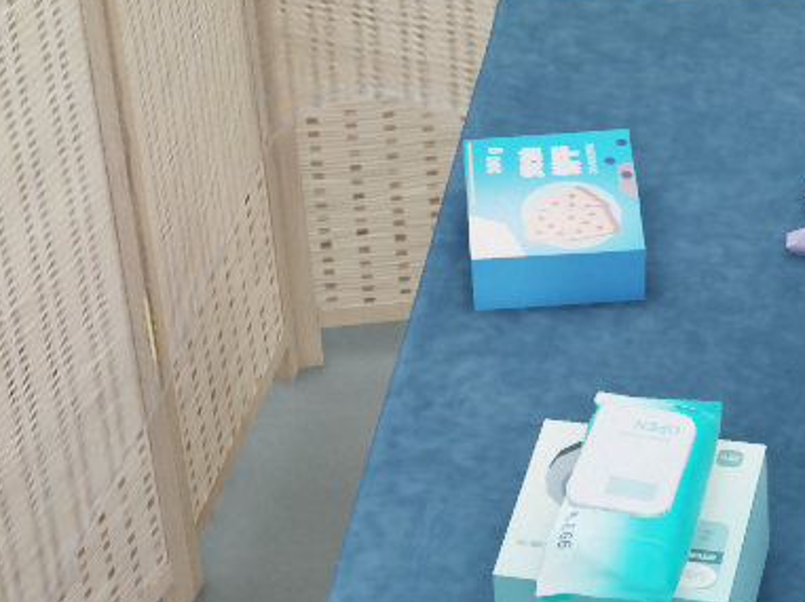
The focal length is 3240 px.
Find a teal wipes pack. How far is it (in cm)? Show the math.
Pixel: (632, 548)
Edge pixels: (566, 485), (699, 518)
Size in pixels = √((699 − 566)² + (518 − 485)²) = 137 px
True size ≈ 9.4 cm
Distance from the camera = focal length × true size ÷ size in pixels = 3240 × 9.4 ÷ 137 = 222.3 cm
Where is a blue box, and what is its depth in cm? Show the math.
Pixel: (546, 246)
Edge pixels: (469, 225), (640, 214)
Size in pixels = √((640 − 469)² + (225 − 214)²) = 171 px
True size ≈ 13.7 cm
Distance from the camera = focal length × true size ÷ size in pixels = 3240 × 13.7 ÷ 171 = 259.6 cm
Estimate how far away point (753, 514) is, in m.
2.264
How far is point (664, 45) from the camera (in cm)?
287.8
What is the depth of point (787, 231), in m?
2.655
